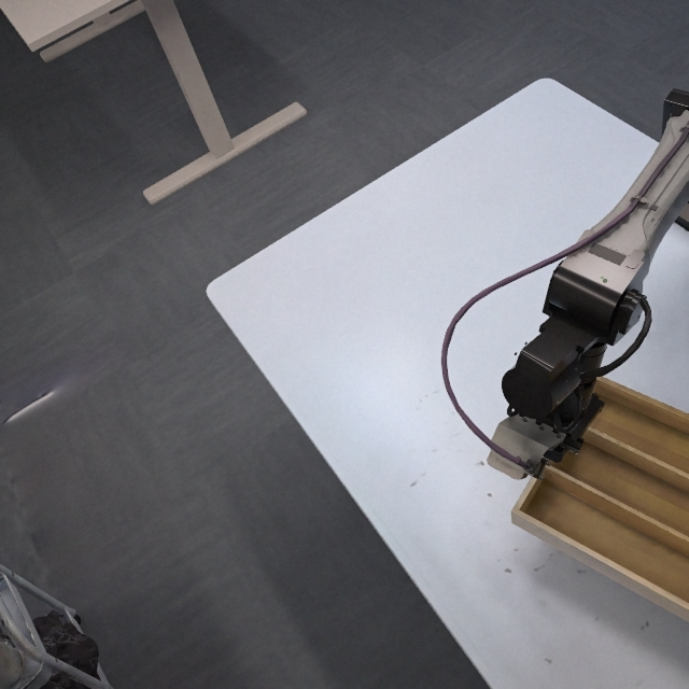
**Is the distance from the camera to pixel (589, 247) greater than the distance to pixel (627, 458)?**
no

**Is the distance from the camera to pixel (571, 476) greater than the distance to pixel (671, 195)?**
yes

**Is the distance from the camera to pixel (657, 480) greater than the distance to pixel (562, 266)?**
yes

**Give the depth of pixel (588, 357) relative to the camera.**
approximately 756 mm

